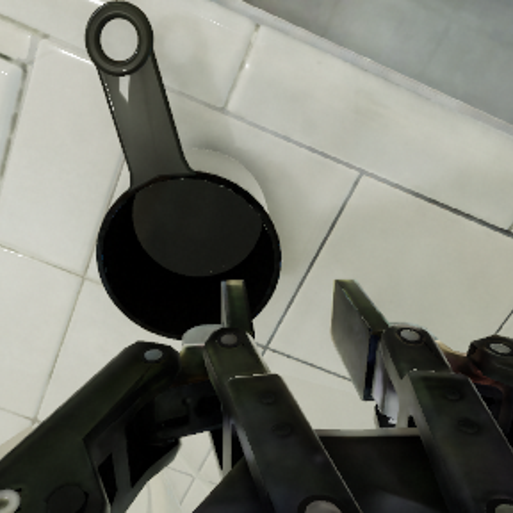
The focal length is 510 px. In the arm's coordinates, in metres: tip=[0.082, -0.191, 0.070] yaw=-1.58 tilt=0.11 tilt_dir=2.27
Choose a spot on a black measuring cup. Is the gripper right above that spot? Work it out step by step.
Black measuring cup: pixel (191, 236)
Spot straight below the gripper: (275, 259)
Offset right in the image ≈ -0.039 m
Offset up in the image ≈ -0.012 m, ignoring height (the point only appears above the landing spot because of the viewpoint)
Image right, in the arm's axes = (cos(yaw), sin(yaw)) = (cos(-1.58), sin(-1.58)) = (-0.009, -1.000)
Image up, in the arm's axes = (-sin(yaw), cos(yaw)) = (1.000, -0.009)
Move = offset right × image right + offset up × image up = -0.039 × (-0.009, -1.000) + (-0.012) × (1.000, -0.009) = (-0.012, 0.039) m
Goal = tip + move = (0.082, -0.191) + (-0.012, 0.039) = (0.070, -0.152) m
Length of the move = √((-0.012)² + 0.039²) = 0.041 m
Lined up (within 0.02 m)? 0.041 ≥ 0.02, so no
